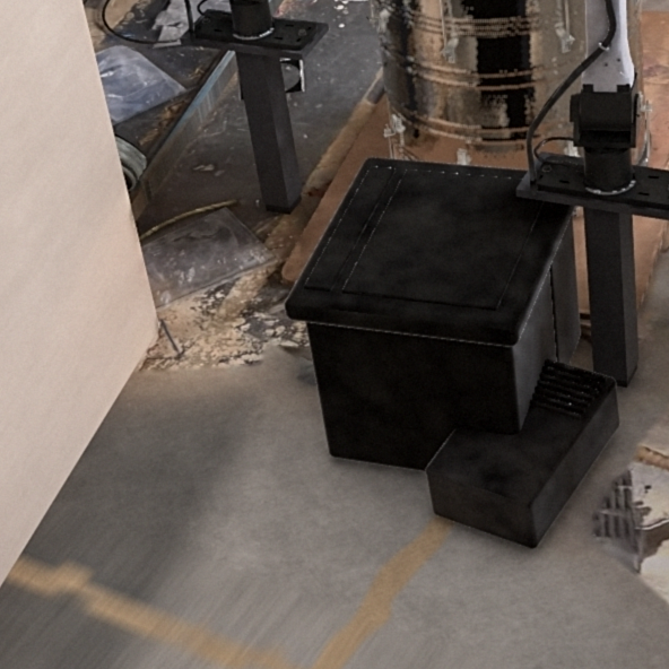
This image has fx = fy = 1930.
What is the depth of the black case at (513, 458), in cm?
274.4
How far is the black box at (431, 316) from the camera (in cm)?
277.0
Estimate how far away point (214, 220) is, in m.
3.29
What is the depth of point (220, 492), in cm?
277.1
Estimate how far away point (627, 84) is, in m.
2.50
